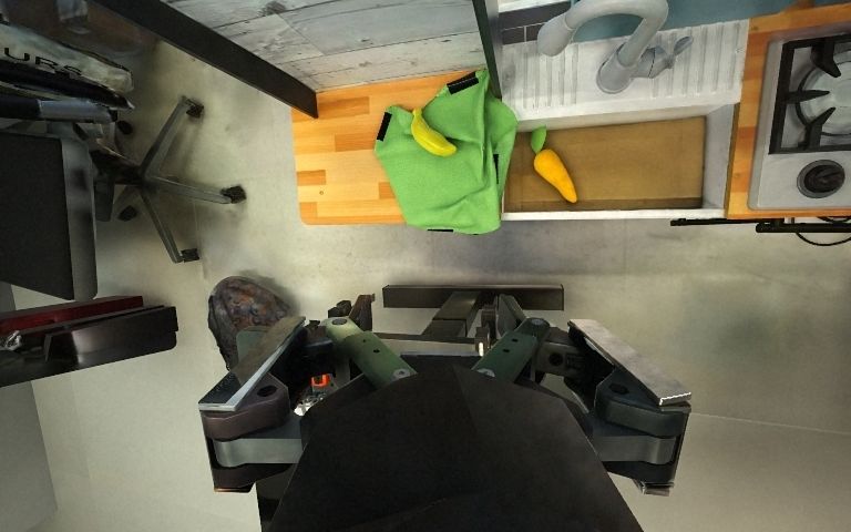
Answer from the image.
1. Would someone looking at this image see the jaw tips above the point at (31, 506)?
Yes.
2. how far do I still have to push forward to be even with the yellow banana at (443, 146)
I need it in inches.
Approx. 15.7 inches.
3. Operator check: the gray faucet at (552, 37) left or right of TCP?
Right.
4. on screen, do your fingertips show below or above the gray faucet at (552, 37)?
In the shot, the fingertips are below the gray faucet at (552, 37).
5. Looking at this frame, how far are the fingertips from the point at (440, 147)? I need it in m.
0.416 meters from the fingertips.
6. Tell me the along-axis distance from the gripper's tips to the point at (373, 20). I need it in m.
Close to 0.294 meters.
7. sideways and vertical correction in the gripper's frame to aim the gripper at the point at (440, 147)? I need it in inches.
Aligning the claw with the point at (440, 147) in the tool frame takes 0.7 inches to the right and 4.6 inches up.
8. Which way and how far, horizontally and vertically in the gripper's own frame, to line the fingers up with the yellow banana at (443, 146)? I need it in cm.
Move 2.4 centimeters to the right and 11.8 centimeters up.
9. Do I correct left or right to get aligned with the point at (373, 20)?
My answer: left.
